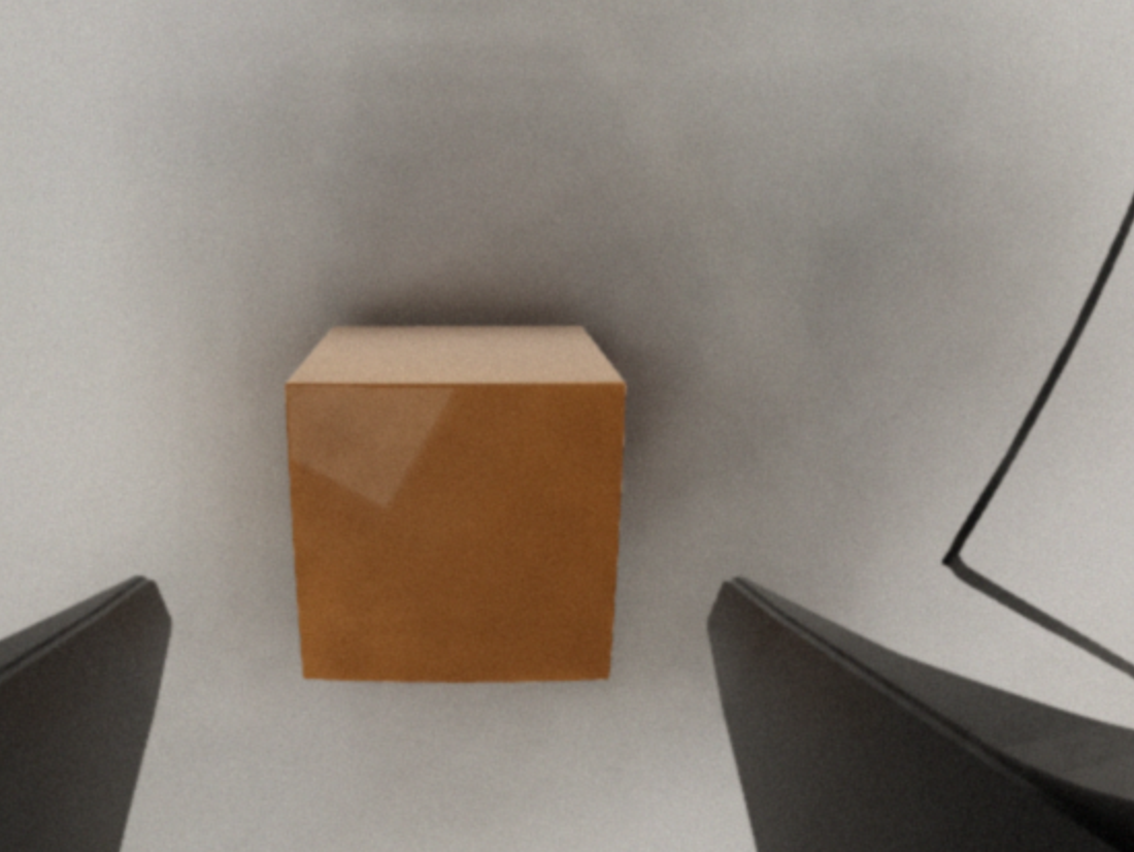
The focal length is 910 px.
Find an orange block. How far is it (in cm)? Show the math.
Position in the image: (475, 461)
Edges: (290, 504), (620, 504)
Apparent span = 620 - 290 = 330 px
Actual span ≈ 4.0 cm
Distance from the camera = focal length * actual span / apparent span = 910 * 4.0 / 330 = 11.0 cm
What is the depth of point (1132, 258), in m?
0.140
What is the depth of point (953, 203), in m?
0.140
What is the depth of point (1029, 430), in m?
0.145
